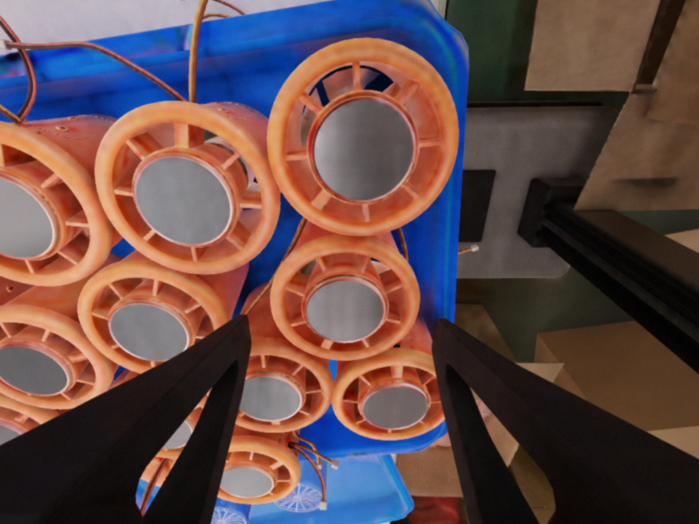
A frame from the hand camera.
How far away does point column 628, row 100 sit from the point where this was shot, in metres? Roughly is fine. 0.62 m
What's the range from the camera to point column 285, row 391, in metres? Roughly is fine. 0.15 m
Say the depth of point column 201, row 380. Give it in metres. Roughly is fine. 0.08 m
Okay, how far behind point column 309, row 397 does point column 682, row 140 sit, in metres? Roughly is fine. 0.50 m
